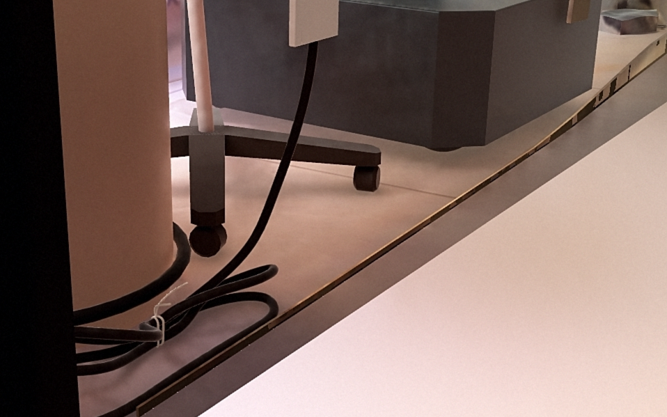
- nearest pick (the black coiled cable seen at (261, 271), the spot at pixel (445, 62)): black coiled cable seen at (261, 271)
- the spot at pixel (164, 173) z distance from camera (m): 1.15
- the spot at pixel (364, 69) camera distance (m): 1.68
- the spot at pixel (290, 80) observed depth (m): 1.76
- the spot at pixel (343, 69) depth (from camera) (m): 1.70
- the spot at pixel (204, 211) z distance from camera (m): 1.30
- spatial distance the black coiled cable seen at (261, 271) to the spot at pixel (445, 62) (m): 0.56
- the spot at pixel (158, 1) camera depth (m): 1.08
